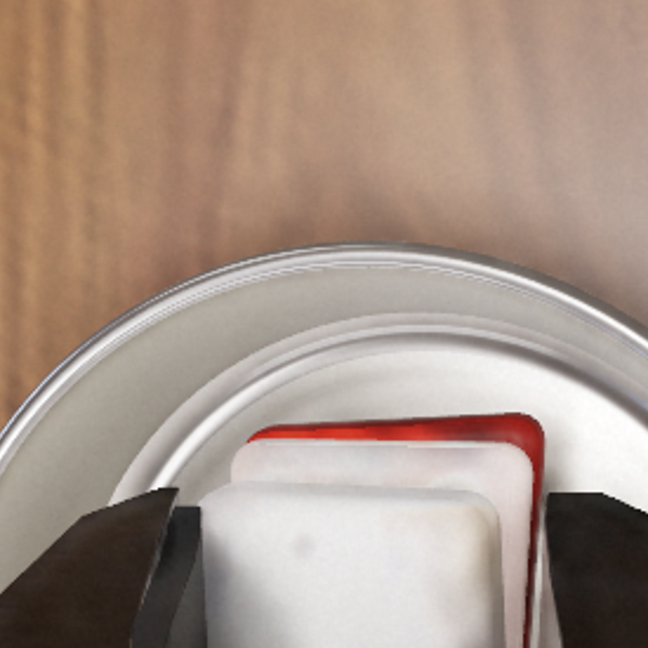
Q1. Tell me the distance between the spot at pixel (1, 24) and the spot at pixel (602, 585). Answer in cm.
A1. The distance is about 11.7 centimeters.

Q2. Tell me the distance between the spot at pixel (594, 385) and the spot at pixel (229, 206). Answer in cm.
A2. The distance is about 5.2 centimeters.

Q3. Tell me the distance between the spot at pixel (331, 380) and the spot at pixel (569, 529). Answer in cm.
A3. The distance is about 5.1 centimeters.

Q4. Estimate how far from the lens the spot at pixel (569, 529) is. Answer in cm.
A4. It's about 11.7 centimeters away.

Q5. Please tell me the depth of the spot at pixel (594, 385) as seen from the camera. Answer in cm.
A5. That's 15.2 centimeters.

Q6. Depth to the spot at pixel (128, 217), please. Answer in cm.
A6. Approximately 17.4 centimeters.

